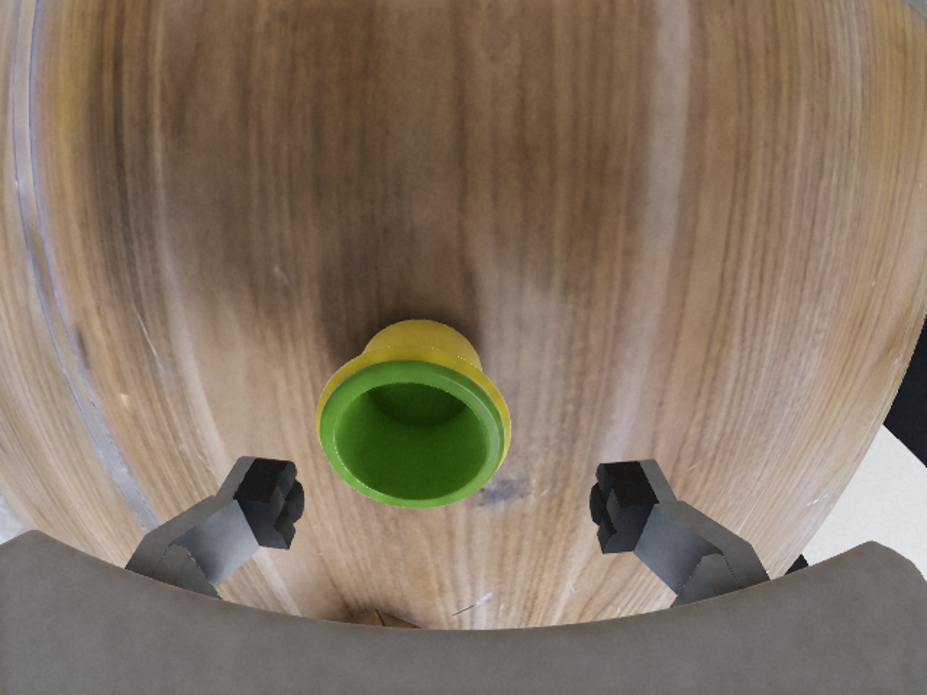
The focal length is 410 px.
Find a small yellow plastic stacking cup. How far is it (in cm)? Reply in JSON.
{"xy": [406, 342], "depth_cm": 11.5}
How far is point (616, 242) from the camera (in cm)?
12.4
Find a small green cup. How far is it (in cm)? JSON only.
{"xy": [371, 426], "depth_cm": 13.4}
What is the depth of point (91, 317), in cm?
12.9
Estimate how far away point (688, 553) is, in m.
0.072
